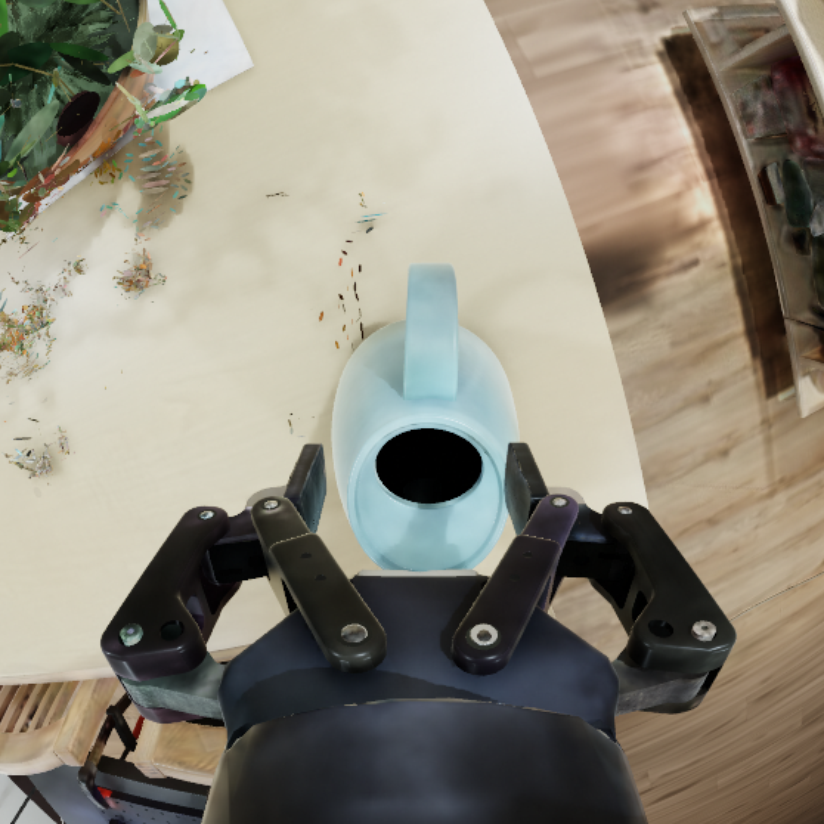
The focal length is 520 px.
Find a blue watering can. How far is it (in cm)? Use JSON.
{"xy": [403, 449], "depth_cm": 41.0}
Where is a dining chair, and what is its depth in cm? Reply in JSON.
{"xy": [24, 724], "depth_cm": 49.8}
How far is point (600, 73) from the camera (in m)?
0.98
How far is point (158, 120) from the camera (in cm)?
25.2
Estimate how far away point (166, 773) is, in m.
0.40
